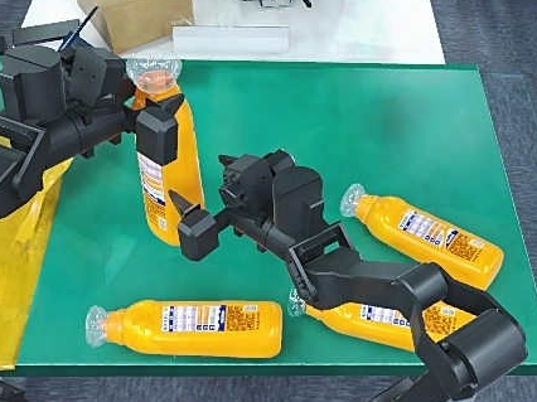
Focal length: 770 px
| gripper opening for the orange bottle at (198, 332) | 9 cm. |
| distance camera to the orange bottle at (198, 332) | 118 cm. |
| the orange bottle at (198, 332) real-world length | 27 cm. |
